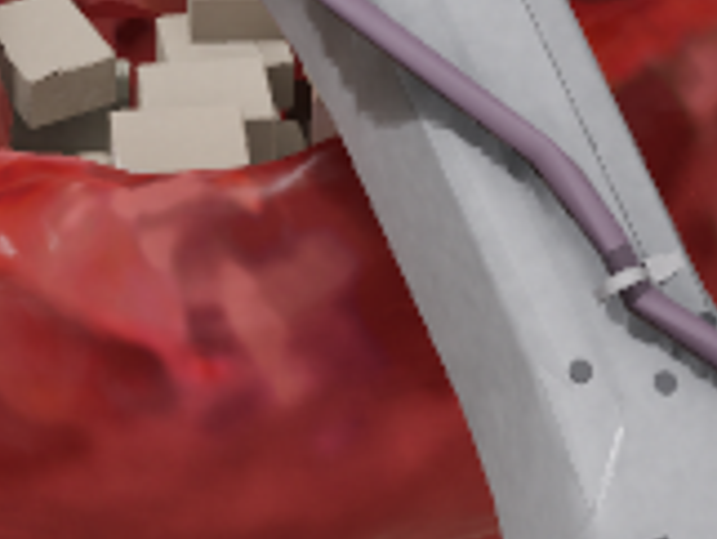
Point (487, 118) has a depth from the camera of 711 mm.
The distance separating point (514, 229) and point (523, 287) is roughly 13 mm.
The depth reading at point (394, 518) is 861 mm.
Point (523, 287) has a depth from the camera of 713 mm.
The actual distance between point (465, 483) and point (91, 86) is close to 172 mm.
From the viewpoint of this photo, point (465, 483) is 862 mm away.
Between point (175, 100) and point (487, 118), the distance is 237 mm.
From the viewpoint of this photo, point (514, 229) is 716 mm away.
